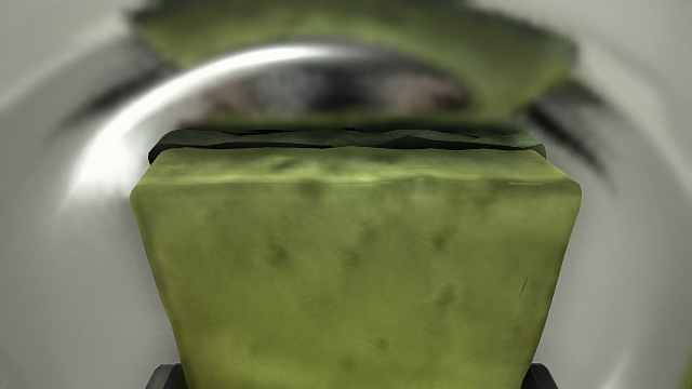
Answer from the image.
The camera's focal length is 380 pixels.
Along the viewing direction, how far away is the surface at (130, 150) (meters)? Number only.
0.08
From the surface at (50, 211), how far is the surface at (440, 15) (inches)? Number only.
3
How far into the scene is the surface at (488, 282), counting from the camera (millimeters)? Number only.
67
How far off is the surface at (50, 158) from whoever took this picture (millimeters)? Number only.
75
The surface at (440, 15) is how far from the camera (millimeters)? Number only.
62
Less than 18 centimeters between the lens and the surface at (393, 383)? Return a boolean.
true
